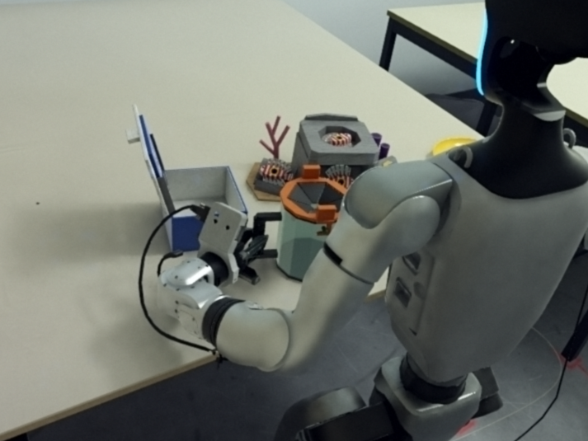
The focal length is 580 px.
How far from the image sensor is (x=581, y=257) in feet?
7.711

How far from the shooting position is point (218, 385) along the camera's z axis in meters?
1.663

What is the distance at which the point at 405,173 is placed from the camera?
0.564 meters

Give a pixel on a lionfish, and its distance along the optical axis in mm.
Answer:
(274, 165), 1067 mm

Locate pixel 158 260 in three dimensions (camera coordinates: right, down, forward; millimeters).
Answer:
(-205, 62, 888)

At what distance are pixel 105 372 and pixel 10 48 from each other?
102.2cm

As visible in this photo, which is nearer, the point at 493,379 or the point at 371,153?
the point at 493,379

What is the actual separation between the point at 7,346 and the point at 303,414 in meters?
0.403

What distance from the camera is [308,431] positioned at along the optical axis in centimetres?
82.6

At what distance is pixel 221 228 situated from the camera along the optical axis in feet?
2.508

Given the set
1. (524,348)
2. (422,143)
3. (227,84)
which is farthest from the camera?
(524,348)

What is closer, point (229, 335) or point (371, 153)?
point (229, 335)

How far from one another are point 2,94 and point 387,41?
130.8 centimetres

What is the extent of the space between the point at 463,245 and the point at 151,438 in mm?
1221

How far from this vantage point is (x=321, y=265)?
572mm

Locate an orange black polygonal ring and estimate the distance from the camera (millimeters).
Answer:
(299, 204), 842 millimeters

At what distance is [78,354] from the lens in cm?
73.6

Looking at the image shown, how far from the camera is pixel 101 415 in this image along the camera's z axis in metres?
1.550

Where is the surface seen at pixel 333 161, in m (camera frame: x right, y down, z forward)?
(0.070, -0.105, 1.016)
